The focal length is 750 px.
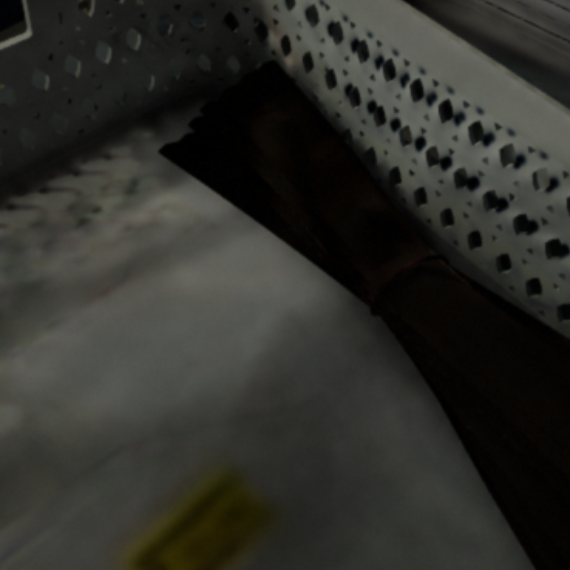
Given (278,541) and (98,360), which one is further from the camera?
(98,360)

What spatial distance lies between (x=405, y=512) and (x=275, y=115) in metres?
0.141

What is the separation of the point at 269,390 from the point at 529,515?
81 millimetres

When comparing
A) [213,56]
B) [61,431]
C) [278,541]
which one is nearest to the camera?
[278,541]

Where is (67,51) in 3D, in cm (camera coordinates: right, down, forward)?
(-7.5, -8.1, 26.8)

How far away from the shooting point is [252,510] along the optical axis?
0.206m

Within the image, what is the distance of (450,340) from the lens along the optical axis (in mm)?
217

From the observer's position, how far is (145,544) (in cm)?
20.2

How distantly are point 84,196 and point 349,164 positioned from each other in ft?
0.315

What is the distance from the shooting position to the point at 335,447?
21.5 cm

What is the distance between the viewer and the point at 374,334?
23.6 centimetres

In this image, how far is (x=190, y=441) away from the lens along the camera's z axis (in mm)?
219

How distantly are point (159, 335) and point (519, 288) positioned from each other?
11.4 cm

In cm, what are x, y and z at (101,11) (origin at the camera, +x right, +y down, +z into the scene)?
(-6.4, -9.6, 26.8)

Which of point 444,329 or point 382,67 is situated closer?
point 444,329

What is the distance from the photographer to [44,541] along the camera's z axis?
20.4cm

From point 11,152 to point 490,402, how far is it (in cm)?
18.5

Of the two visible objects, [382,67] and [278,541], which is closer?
[278,541]

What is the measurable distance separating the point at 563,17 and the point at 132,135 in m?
0.170

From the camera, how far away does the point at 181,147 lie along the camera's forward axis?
0.286 metres

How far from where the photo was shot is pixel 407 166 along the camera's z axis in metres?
0.252

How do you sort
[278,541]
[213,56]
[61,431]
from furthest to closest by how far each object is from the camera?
[213,56] > [61,431] > [278,541]

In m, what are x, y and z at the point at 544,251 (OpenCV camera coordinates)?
(0.078, -0.010, 0.220)
